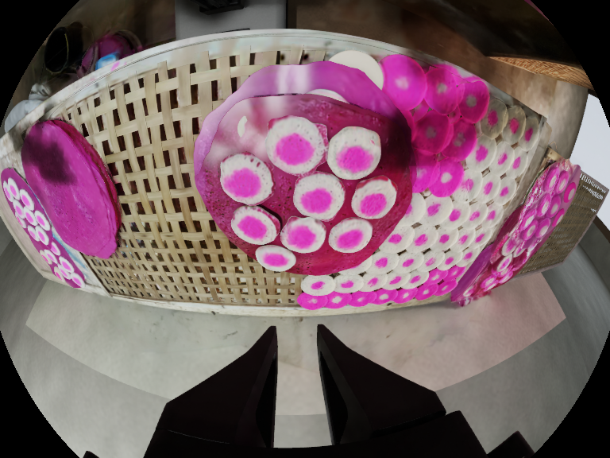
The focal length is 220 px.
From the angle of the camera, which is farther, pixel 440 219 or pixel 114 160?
pixel 440 219

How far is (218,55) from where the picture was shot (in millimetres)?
207

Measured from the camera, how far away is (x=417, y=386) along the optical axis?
0.041m

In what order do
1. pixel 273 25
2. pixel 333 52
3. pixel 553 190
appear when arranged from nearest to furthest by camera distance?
pixel 333 52 → pixel 553 190 → pixel 273 25

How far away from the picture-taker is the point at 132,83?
204mm

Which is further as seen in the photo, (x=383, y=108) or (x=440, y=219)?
(x=440, y=219)

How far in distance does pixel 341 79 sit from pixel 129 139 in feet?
1.111

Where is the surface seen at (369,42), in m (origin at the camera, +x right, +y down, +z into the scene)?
(0.082, -0.237, 0.203)

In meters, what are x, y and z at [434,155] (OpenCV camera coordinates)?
(0.214, -0.122, 0.310)

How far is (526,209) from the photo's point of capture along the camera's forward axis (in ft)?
1.294

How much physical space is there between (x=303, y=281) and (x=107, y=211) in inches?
18.70

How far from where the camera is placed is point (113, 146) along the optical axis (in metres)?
0.264

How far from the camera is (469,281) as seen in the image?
58.8cm

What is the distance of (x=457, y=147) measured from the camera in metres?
0.297

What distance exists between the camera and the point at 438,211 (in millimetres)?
384

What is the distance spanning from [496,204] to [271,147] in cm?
51.2

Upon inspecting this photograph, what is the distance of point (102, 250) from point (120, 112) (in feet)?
1.263
